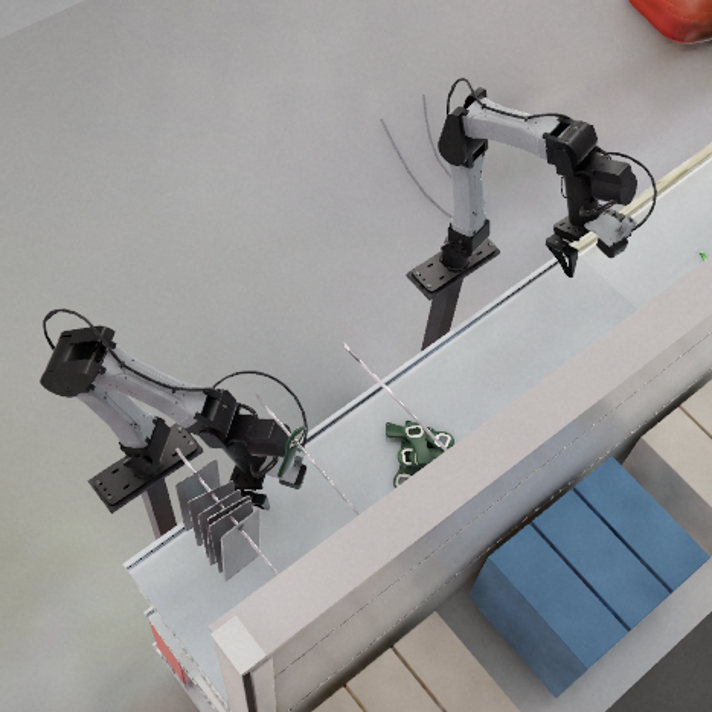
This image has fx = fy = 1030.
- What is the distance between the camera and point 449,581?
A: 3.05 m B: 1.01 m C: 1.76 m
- C
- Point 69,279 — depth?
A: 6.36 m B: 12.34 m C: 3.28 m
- C
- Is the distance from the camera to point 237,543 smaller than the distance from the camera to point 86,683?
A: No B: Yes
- B
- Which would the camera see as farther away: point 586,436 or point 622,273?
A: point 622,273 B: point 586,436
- A
